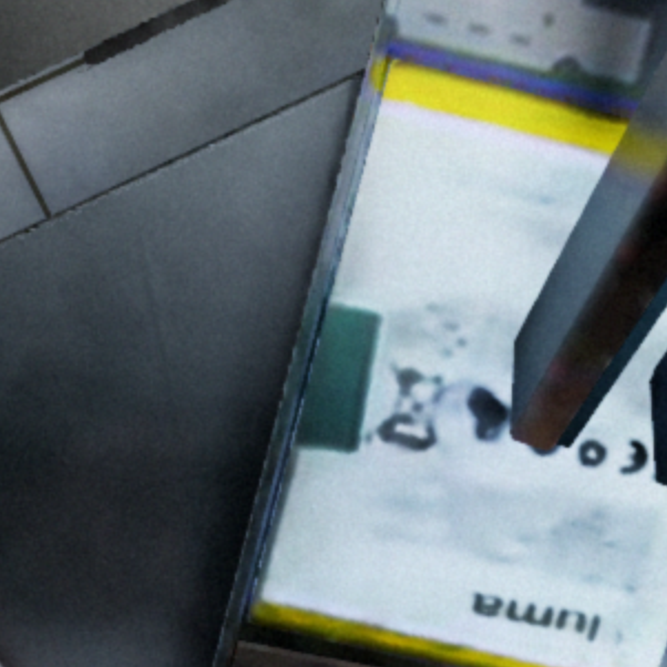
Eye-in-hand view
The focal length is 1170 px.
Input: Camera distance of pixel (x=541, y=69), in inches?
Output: The depth is 6.4 inches.
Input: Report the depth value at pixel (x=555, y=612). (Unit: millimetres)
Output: Its depth is about 179 millimetres.
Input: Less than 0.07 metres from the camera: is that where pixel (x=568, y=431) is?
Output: nope
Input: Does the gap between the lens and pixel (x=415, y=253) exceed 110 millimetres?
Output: yep
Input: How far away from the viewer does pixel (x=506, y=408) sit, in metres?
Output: I'd say 0.171 metres.
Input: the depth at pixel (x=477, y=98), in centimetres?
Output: Approximately 16.0 centimetres.
